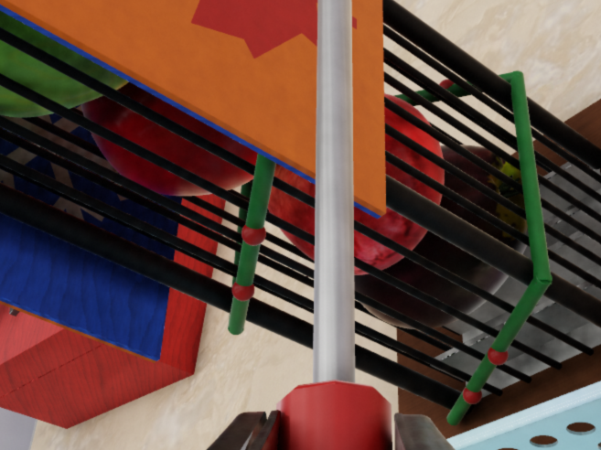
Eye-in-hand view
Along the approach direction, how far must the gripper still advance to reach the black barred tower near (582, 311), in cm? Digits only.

15.6

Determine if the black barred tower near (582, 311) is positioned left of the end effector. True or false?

false

